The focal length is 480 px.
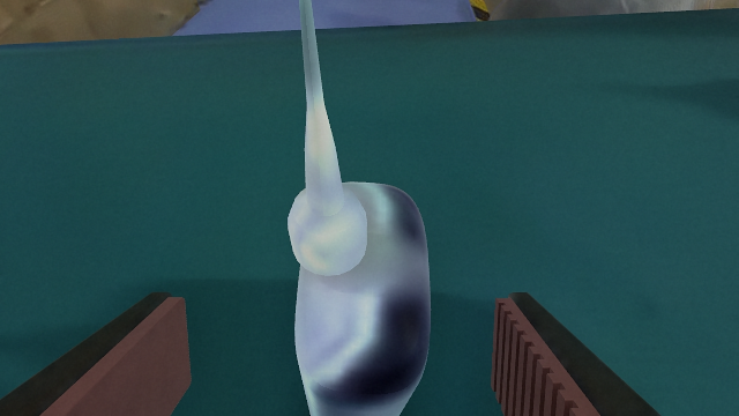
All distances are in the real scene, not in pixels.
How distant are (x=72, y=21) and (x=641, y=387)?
53.67 inches

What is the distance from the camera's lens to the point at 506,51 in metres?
0.234

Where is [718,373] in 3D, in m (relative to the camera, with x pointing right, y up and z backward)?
(0.108, -0.051, -0.149)

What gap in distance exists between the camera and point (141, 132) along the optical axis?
205mm

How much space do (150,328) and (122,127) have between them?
15.2cm

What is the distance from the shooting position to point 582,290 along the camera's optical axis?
16.4 cm

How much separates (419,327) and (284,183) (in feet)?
0.360

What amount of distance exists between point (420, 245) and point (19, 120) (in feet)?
0.651

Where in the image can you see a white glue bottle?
(343, 316)

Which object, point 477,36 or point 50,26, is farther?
point 50,26

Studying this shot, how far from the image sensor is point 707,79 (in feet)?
0.732

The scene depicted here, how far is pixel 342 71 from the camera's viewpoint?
22.6 cm

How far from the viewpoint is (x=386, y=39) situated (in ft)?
0.784

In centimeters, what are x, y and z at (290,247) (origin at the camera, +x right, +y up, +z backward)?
(-2.9, -1.4, -17.4)

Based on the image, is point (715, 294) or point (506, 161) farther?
point (506, 161)

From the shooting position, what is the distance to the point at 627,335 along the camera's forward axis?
0.511 ft

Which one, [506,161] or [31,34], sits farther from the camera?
[31,34]

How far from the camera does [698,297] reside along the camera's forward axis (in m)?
0.163
